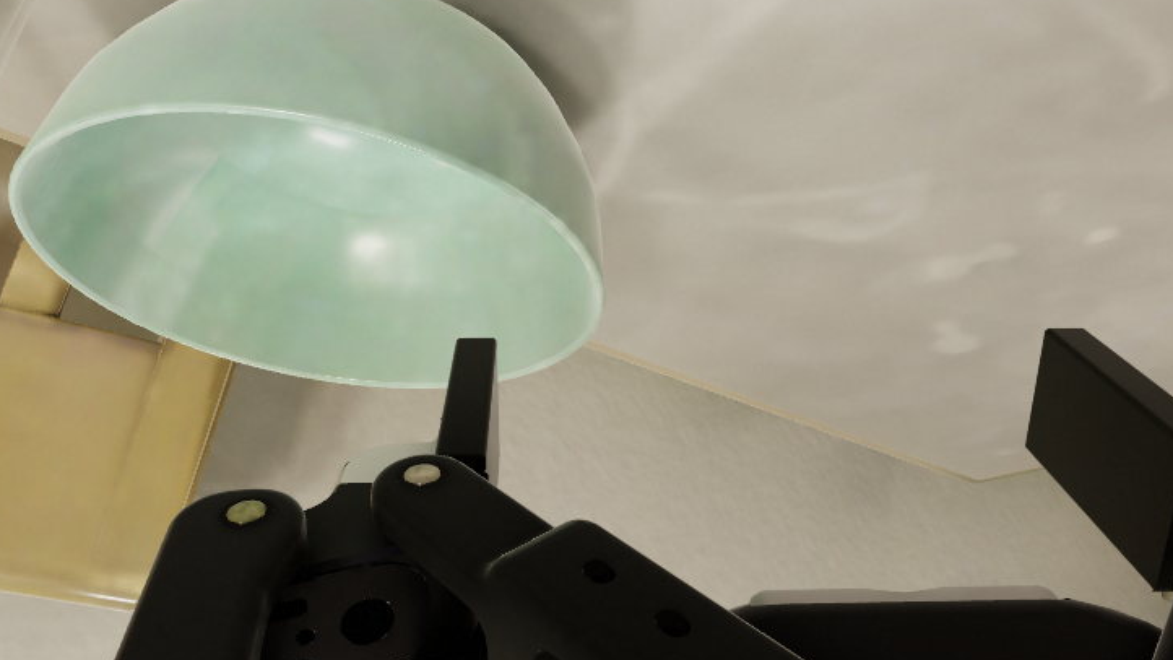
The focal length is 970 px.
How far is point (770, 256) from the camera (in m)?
0.363
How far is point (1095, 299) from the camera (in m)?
0.366
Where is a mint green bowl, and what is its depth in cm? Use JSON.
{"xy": [242, 127], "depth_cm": 29.7}
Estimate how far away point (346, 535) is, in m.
0.109
